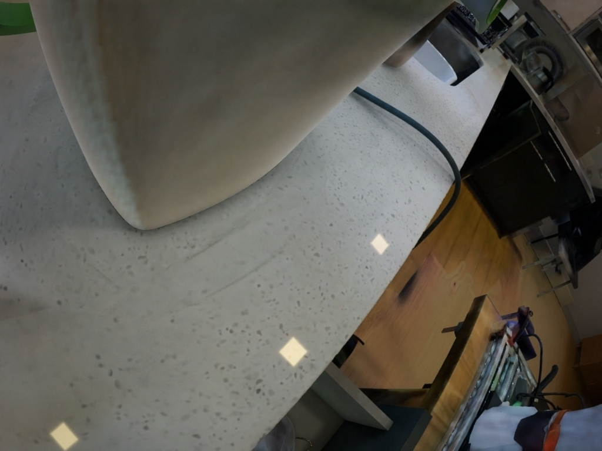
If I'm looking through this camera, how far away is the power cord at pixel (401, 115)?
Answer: Approximately 13.2 in.
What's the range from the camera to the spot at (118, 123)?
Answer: The camera is 2.9 in from the spot at (118, 123).
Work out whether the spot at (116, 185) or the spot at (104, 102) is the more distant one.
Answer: The spot at (116, 185) is deeper.
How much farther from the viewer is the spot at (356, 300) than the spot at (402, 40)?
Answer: Roughly 4.8 in.
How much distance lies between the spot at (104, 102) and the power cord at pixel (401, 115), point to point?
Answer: Somewhere around 13.3 in.
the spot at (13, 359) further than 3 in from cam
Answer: yep
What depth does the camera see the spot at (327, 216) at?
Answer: It's about 9.8 in away.
